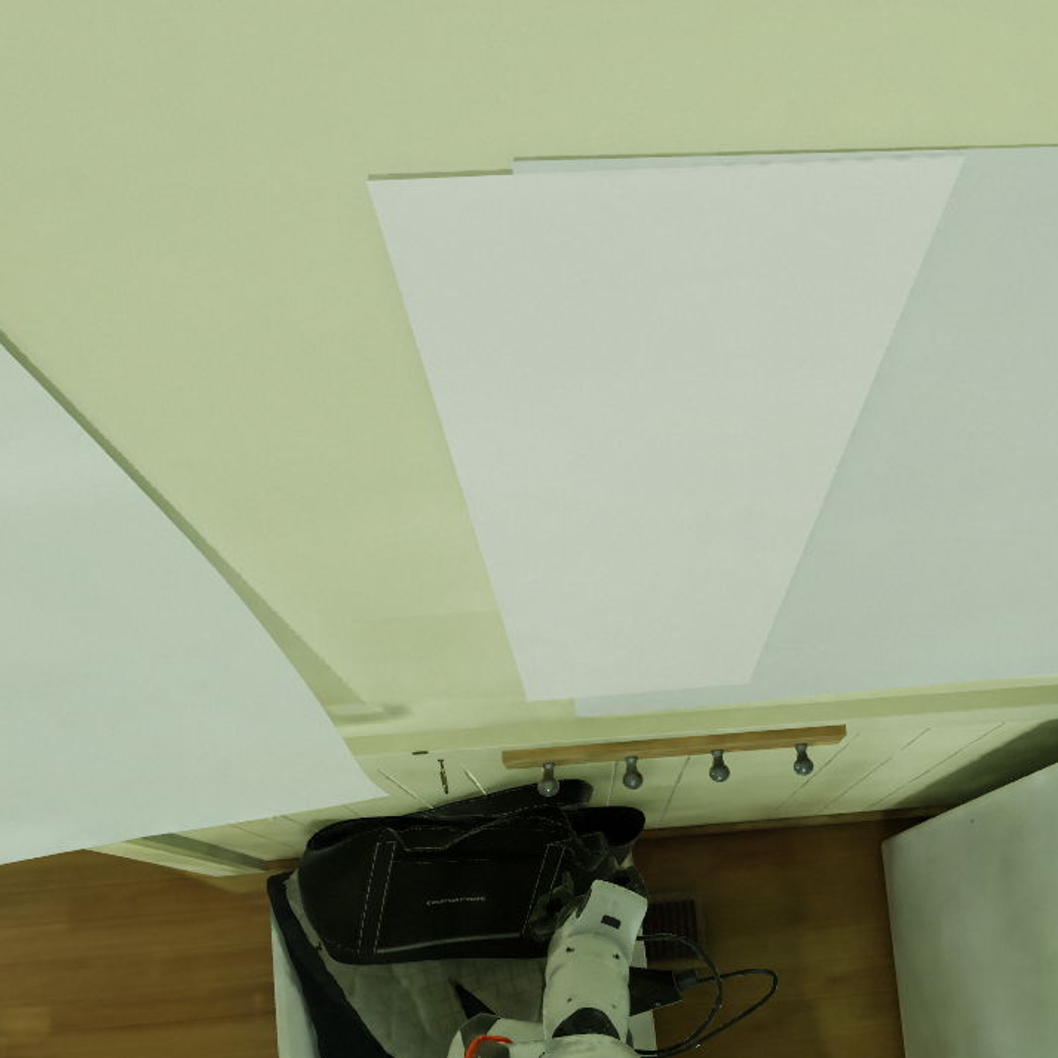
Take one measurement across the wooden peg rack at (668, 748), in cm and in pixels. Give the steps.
Physical size ≈ 31.9 cm
Edges: (501, 760), (847, 733)
Apparent size = sqrt((847 - 501)^2 + (760 - 733)^2) = 347 px
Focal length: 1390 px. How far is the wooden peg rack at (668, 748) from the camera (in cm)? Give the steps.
Distance = focal length * physical size / apparent size = 1390 * 31.9 / 347 = 127.8 cm
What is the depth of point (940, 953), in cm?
200.6
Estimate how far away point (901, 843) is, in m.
2.221
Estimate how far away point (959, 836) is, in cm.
185.4
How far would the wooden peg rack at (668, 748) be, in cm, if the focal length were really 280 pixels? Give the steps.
Distance = focal length * physical size / apparent size = 280 * 31.9 / 347 = 25.7 cm
